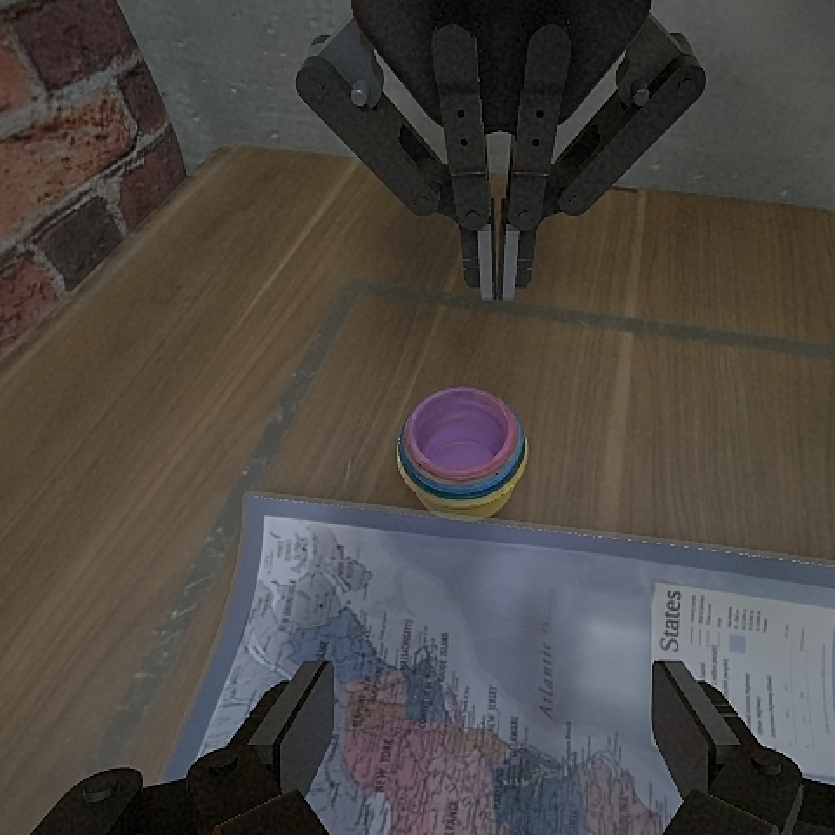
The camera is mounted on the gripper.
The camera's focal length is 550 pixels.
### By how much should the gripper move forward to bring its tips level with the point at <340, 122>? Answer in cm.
Around 3.1 cm to go.

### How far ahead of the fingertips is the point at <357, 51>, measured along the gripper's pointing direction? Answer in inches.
It's 0.9 in.

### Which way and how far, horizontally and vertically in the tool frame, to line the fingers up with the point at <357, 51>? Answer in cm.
The in-plane displacement from the gripper axis to the point at <357, 51> amounts to 4.1 cm to the left and 18.3 cm up.

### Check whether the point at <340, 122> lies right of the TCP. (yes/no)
No.

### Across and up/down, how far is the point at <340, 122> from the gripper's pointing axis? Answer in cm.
Move 4.8 cm to the left and 16.6 cm up.

